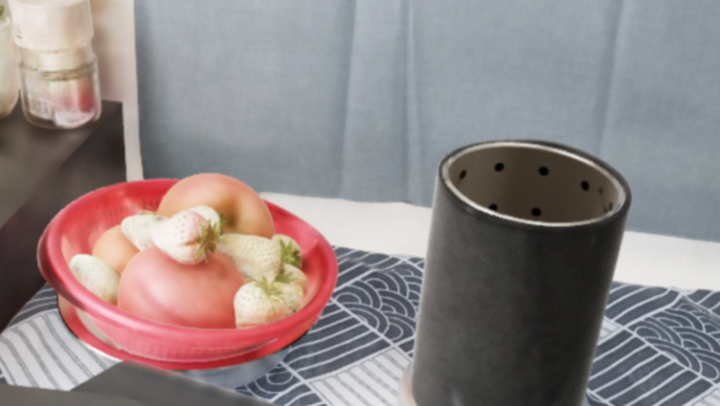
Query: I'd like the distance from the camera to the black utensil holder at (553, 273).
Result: Around 50.1 cm.
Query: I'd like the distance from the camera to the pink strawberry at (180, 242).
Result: Around 55.4 cm.
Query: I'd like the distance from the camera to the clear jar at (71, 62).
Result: Around 74.8 cm.
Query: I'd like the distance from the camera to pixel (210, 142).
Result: Around 82.6 cm.
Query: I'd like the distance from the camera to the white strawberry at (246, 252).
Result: Around 59.5 cm.
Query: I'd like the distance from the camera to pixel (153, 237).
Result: Around 57.0 cm.
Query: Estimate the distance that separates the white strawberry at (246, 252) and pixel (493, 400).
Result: Straight line: 17.6 cm.
